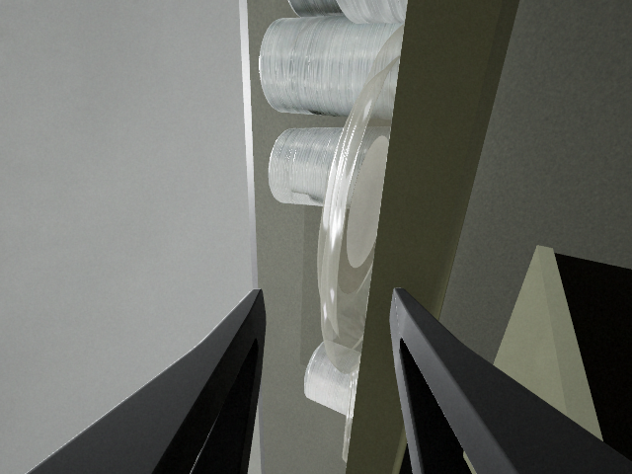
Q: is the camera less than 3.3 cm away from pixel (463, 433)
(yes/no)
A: No
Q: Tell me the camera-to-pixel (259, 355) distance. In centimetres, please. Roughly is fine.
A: 10
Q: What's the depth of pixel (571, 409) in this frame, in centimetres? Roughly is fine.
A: 24
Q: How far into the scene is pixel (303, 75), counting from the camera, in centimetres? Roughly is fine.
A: 56
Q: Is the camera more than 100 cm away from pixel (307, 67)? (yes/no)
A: No
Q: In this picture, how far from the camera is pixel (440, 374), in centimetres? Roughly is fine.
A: 7
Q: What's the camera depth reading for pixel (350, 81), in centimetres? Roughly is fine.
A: 53
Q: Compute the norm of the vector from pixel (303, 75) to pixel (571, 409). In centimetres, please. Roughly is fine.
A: 53
